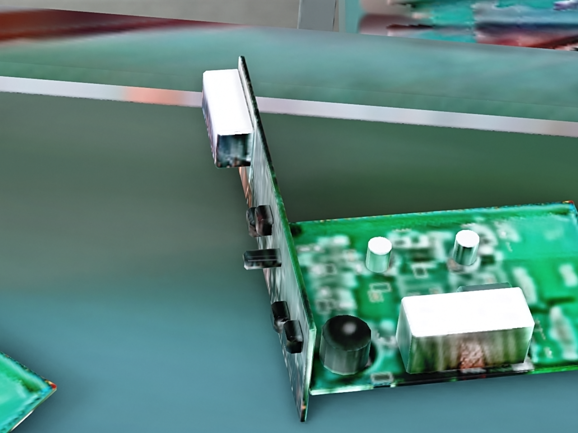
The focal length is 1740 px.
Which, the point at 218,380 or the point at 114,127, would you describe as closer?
the point at 218,380

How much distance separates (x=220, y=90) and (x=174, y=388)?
8.4cm

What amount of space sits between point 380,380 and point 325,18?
1.093 meters

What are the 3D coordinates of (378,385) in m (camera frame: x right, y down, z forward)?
(0.021, 0.040, 0.415)

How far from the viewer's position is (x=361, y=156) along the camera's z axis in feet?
1.628

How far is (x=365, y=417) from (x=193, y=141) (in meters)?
0.109

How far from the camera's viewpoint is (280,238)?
428 millimetres

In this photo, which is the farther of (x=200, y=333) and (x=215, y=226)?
(x=215, y=226)

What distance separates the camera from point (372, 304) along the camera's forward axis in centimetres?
43.4

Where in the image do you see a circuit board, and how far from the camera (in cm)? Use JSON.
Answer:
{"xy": [368, 271], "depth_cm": 44.3}

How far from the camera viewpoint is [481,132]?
50.7cm

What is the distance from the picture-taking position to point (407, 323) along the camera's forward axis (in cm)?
41.4

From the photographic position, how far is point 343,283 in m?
0.439

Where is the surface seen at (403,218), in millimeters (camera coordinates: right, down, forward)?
(30, 0, 458)

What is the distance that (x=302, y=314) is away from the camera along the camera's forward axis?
406 mm

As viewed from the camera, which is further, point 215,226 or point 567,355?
point 215,226

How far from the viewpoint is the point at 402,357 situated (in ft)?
1.382

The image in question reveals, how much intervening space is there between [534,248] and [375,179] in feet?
0.186
